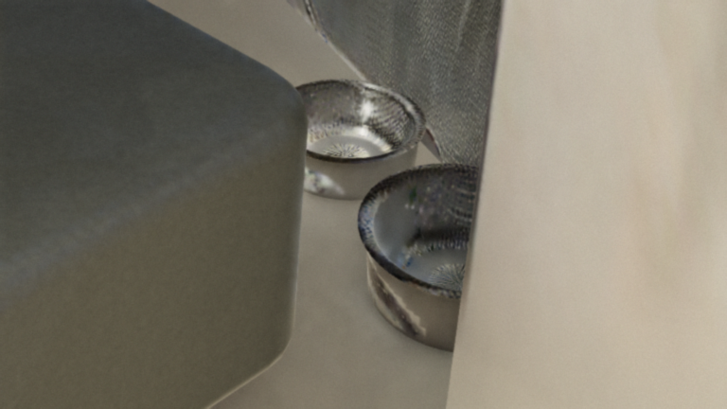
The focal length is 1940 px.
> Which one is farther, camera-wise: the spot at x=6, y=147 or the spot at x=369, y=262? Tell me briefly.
Probably the spot at x=369, y=262.
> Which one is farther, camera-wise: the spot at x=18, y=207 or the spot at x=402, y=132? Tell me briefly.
Probably the spot at x=402, y=132.
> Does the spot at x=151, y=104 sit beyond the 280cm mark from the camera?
No.
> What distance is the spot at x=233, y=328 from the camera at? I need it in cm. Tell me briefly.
128cm from the camera.
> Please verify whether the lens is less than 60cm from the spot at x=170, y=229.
No.
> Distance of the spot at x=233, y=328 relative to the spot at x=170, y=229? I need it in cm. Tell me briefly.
About 13cm.
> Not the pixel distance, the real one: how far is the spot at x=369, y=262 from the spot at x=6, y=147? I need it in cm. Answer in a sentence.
They're about 38cm apart.
